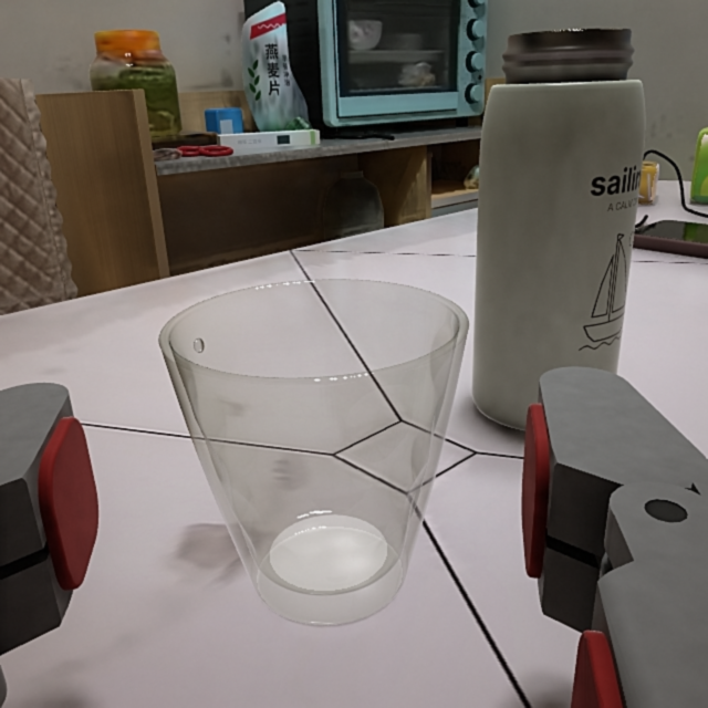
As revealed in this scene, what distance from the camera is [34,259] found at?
3.627ft

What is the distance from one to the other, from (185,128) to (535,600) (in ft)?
4.453

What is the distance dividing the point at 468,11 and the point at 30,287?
1.009 meters

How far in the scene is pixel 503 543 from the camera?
0.753ft

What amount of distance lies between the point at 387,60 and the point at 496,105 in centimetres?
110.7

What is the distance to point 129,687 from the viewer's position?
179 mm

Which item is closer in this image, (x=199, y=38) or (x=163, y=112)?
(x=163, y=112)

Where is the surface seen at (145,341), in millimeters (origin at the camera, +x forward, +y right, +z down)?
(430, -134, -8)

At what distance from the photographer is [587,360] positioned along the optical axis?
0.928 ft

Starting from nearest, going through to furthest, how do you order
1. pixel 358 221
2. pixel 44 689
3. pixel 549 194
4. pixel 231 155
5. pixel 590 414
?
pixel 590 414
pixel 44 689
pixel 549 194
pixel 231 155
pixel 358 221

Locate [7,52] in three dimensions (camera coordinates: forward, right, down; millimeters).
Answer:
(1158, -598, -520)

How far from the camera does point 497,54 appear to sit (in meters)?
1.492

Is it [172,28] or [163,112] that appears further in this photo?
[172,28]

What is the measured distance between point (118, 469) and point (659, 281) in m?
0.419

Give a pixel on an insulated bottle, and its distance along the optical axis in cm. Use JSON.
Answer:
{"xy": [544, 138], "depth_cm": 25.2}

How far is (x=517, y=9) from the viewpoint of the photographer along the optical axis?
1.428 m

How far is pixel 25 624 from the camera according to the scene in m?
0.127

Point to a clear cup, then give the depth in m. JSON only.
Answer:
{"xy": [325, 401], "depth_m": 0.150}

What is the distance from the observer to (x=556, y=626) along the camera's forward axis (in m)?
0.194
